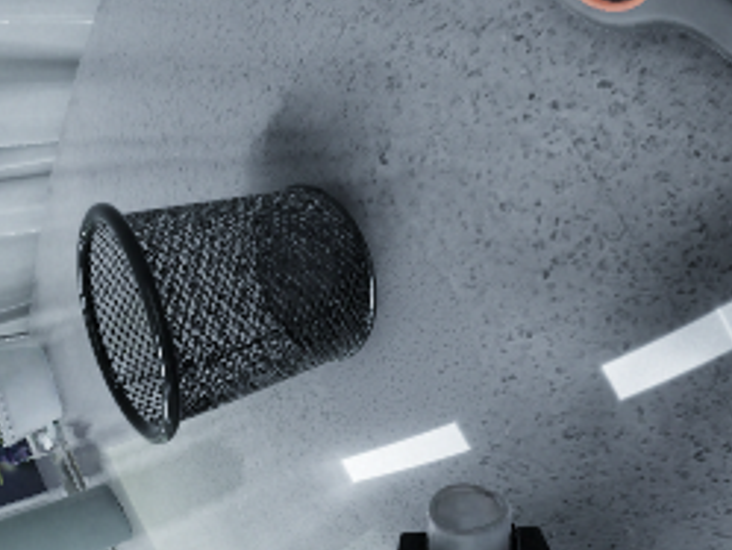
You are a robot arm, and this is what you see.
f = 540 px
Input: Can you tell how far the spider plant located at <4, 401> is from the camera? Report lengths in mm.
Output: Looks like 792 mm.
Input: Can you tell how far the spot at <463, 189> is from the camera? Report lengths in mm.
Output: Looks like 181 mm.
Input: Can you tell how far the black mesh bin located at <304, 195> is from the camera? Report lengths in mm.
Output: Looks like 226 mm.
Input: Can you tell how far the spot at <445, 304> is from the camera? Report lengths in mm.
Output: Looks like 199 mm.
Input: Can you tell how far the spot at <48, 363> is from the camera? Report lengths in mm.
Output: Looks like 896 mm.
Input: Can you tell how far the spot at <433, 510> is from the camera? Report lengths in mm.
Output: Looks like 94 mm.
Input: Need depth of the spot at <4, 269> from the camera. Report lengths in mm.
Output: Approximately 759 mm.
